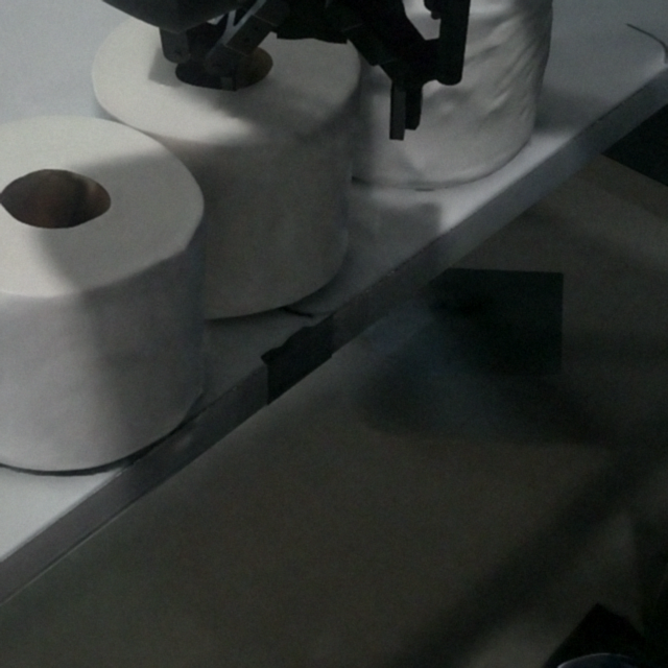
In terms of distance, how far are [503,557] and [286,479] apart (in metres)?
0.227

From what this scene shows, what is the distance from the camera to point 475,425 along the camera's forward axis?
1987mm

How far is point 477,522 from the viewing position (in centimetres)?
188.1

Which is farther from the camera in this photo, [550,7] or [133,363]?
[550,7]

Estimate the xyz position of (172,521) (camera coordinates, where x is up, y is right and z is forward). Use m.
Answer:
(-0.177, -0.153, 1.870)

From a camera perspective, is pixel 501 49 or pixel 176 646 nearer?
pixel 501 49

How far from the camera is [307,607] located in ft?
5.874

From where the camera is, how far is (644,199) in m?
2.295

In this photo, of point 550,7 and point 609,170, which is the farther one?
point 609,170

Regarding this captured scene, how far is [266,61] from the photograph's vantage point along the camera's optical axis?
928mm

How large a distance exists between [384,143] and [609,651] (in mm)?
874

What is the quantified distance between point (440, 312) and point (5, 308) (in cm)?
135.9

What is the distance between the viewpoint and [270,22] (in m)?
0.845

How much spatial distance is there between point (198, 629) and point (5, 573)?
965 millimetres

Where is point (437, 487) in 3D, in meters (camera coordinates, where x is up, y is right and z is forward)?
(-0.149, 0.101, 1.916)

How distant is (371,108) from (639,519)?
98.3cm

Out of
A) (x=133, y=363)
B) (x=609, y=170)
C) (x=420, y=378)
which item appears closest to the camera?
(x=133, y=363)

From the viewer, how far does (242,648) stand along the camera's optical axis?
1.751 meters

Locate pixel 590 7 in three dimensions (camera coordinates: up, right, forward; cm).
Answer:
(19.3, 15.1, 116.7)

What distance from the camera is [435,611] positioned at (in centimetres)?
179.2

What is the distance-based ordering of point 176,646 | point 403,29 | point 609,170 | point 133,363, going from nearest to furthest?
1. point 133,363
2. point 403,29
3. point 176,646
4. point 609,170

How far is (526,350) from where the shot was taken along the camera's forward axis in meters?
2.079

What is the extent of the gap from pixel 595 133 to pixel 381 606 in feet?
2.648
